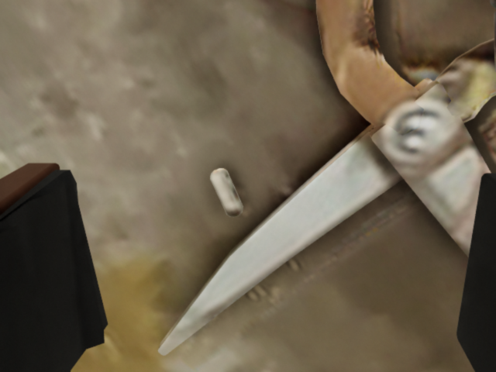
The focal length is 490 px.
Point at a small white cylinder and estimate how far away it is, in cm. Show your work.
Position in the image: (228, 191)
Opposite edges: (216, 169), (237, 216)
Apparent size = sqrt((237 - 216)^2 + (216 - 169)^2) = 51 px
Physical size ≈ 1.4 cm
Depth = focal length * physical size / apparent size = 490 * 1.4 / 51 = 13.5 cm
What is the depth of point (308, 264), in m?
0.14
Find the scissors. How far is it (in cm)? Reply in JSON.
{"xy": [422, 153], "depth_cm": 11.9}
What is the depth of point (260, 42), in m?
0.12
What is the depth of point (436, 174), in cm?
12.1
